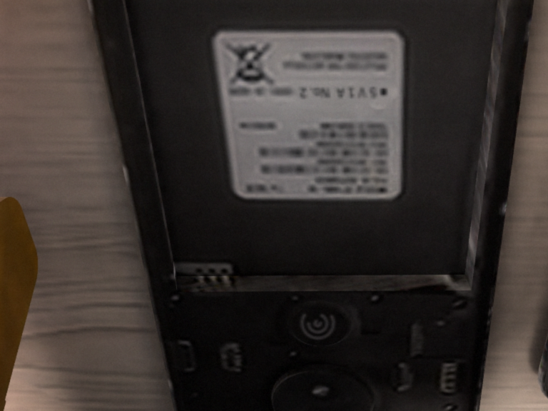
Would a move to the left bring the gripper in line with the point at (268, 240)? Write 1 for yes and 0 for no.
1

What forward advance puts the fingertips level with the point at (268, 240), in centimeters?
3.2

